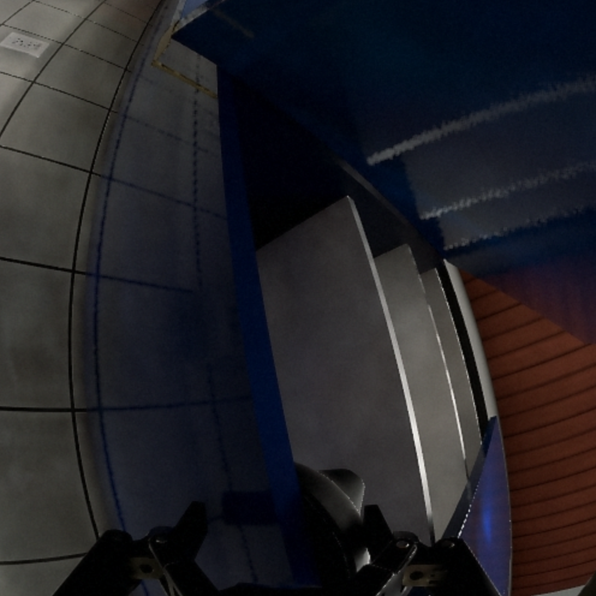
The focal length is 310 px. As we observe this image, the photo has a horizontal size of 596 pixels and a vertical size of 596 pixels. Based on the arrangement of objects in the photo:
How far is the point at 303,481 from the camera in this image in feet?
0.437

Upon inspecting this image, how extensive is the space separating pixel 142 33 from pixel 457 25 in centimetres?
112.8

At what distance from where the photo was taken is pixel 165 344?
184 millimetres

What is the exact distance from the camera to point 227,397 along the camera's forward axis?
0.139 metres

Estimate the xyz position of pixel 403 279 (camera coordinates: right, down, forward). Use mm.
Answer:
(216, -38, 605)

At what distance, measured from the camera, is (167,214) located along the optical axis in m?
0.208

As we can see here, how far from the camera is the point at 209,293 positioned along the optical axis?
0.157 m

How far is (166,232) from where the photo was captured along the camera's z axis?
8.04 inches

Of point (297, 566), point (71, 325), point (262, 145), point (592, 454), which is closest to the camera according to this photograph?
point (297, 566)

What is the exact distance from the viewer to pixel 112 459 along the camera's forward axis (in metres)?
0.250

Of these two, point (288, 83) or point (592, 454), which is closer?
point (288, 83)

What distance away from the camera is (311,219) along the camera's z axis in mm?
452

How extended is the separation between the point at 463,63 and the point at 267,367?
0.163m

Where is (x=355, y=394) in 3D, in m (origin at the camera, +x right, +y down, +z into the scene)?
(0.072, 0.122, 0.371)

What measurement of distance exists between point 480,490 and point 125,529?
0.453 meters

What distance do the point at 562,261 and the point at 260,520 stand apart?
327 millimetres

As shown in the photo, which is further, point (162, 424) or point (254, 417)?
point (162, 424)

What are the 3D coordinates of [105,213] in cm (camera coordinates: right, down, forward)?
(-26.8, -11.7, 35.7)

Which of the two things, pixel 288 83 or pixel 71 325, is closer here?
pixel 288 83

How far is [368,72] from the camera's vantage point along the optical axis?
0.134 m

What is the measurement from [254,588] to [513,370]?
1.211 meters

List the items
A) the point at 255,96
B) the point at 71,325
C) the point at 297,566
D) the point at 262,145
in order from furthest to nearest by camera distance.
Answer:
1. the point at 71,325
2. the point at 262,145
3. the point at 255,96
4. the point at 297,566

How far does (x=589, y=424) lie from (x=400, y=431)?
42.00 inches
